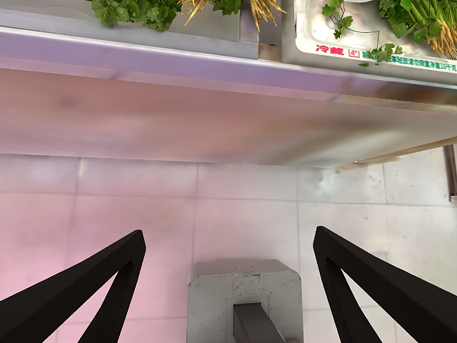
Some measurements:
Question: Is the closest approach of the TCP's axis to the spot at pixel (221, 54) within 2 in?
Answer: No.

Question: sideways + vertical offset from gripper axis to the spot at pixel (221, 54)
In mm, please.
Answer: 17 mm left, 96 mm up.

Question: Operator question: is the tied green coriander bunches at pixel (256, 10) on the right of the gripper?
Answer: Yes.

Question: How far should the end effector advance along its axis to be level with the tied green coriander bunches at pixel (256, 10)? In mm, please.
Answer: 333 mm.

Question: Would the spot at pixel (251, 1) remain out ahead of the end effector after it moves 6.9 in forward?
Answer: Yes.

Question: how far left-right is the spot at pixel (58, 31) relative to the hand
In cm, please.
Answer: 25 cm left.

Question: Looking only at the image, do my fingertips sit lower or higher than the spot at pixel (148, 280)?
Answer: Higher.

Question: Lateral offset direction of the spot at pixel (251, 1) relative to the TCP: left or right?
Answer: Right.

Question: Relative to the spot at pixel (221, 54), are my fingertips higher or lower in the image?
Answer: Lower.

